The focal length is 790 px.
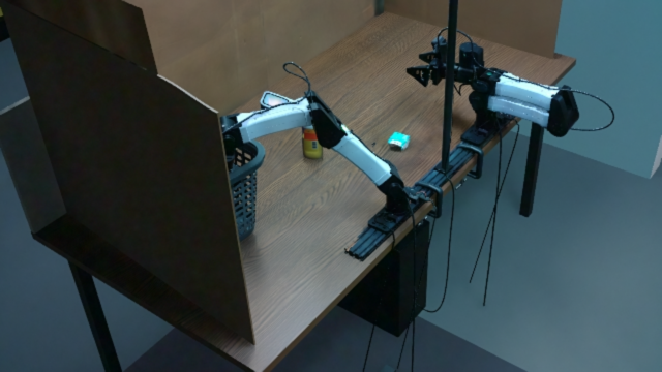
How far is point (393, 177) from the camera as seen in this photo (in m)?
2.110

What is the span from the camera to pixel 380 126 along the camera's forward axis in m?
2.601

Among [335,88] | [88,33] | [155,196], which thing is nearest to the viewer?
[88,33]

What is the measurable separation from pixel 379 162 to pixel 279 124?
303 millimetres

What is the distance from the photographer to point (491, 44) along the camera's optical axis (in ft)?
9.844

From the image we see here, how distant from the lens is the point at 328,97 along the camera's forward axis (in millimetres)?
2754

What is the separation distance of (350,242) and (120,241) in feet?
2.019

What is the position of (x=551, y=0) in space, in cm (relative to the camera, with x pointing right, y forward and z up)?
(77.1, 277.7, 64.9)

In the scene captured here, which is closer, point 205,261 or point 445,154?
point 205,261

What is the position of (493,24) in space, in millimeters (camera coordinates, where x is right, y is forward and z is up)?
(609, 2972, 605)

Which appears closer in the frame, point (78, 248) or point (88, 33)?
point (88, 33)

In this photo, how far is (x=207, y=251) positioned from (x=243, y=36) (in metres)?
1.029

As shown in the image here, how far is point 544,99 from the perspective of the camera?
91.10 inches

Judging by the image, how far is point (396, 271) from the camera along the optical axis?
2.652 meters

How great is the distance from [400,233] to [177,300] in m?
0.627

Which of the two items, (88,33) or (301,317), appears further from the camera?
(301,317)

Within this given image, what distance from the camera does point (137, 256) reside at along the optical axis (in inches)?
82.70

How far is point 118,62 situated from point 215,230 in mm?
409

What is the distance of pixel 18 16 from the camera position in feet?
6.126

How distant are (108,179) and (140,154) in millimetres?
221

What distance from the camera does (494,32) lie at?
9.803ft

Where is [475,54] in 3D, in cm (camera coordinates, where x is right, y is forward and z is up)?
(43.2, 238.2, 39.5)

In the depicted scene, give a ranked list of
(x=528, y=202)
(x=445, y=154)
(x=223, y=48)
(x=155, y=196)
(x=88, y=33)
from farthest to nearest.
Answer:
(x=528, y=202), (x=223, y=48), (x=445, y=154), (x=155, y=196), (x=88, y=33)
